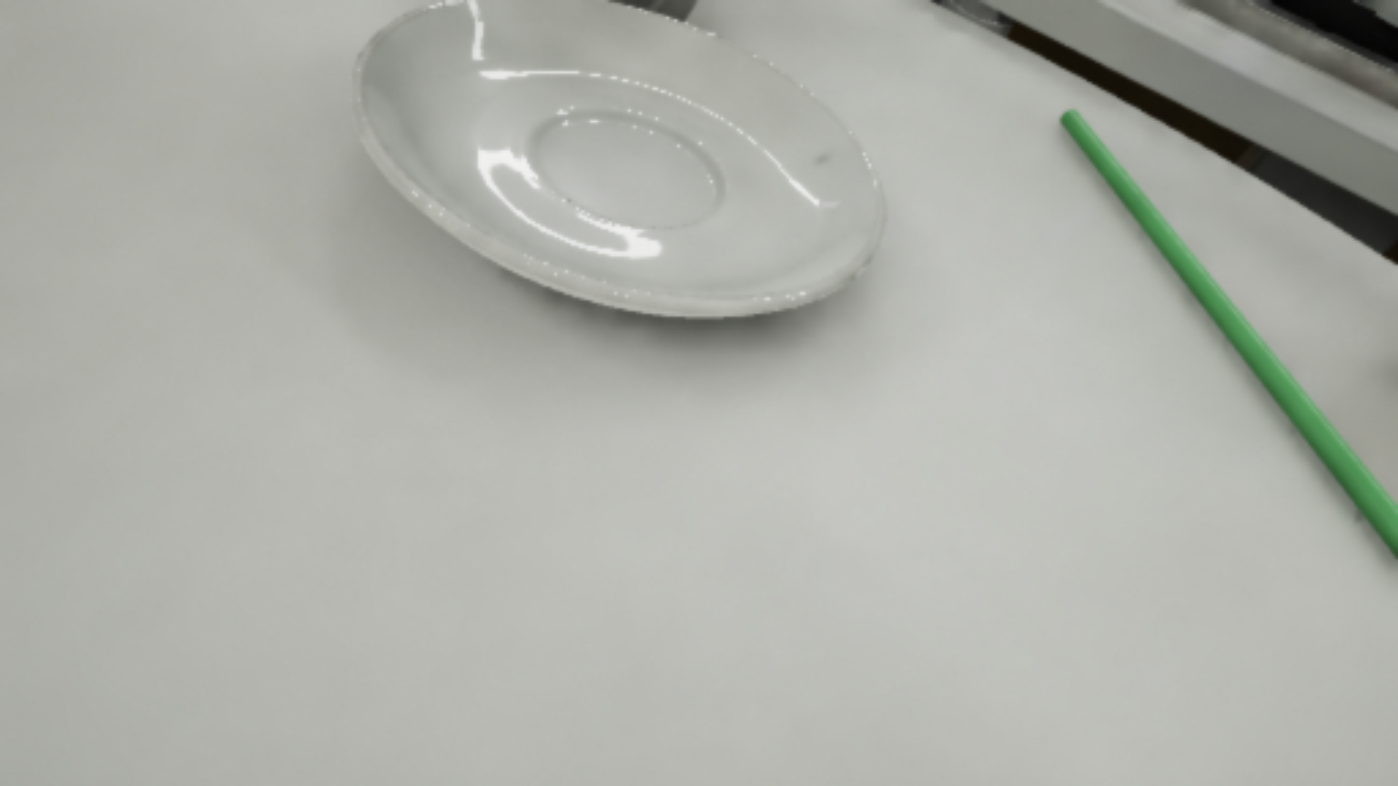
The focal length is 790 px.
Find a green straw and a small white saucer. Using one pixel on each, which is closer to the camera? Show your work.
Green straw: pixel (1208, 293), depth ≈ 27.6 cm
Small white saucer: pixel (629, 124), depth ≈ 24.0 cm
Depths: 24.0 < 27.6
Closer: small white saucer
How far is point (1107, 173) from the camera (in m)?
0.327
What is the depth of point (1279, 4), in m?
0.438
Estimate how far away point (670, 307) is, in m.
0.167
